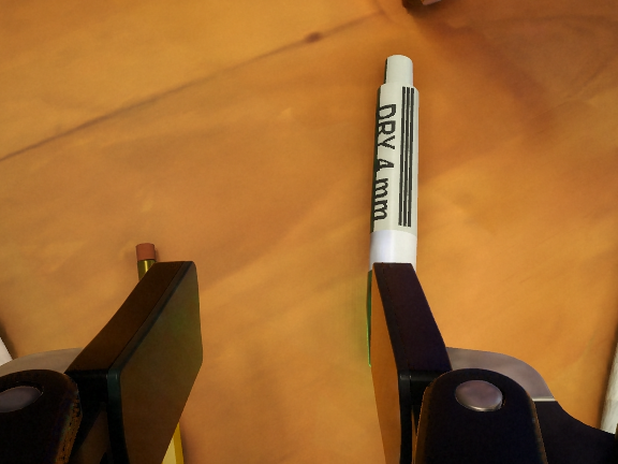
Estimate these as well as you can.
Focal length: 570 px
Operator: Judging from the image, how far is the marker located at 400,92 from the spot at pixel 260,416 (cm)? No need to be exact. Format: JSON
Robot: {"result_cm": 13}
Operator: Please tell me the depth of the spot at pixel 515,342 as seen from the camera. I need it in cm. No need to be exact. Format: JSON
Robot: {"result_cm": 21}
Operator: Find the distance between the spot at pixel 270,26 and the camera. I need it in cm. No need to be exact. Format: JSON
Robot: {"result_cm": 24}
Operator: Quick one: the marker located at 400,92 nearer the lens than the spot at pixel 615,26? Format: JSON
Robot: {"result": true}
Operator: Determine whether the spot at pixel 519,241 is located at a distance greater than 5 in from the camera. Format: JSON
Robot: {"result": true}
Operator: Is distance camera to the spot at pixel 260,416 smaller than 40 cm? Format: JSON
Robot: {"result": true}
